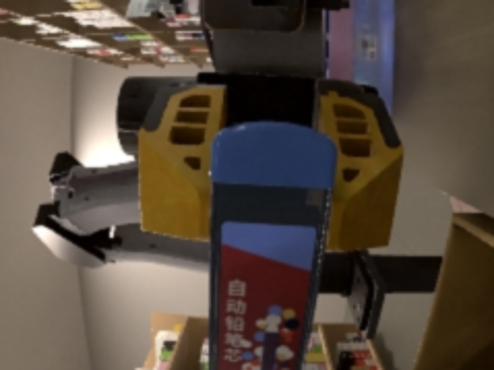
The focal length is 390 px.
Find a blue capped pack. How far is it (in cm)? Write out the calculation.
Location: (278, 251)
Edge pixels: (208, 307), (314, 314)
Apparent size = √((314 - 208)² + (314 - 307)²) = 106 px
Real size ≈ 3.0 cm
Distance = focal length · real size / apparent size = 390 · 3.0 / 106 = 11.0 cm
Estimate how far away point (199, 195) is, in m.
0.10
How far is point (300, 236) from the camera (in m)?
0.10
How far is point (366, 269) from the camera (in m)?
0.49
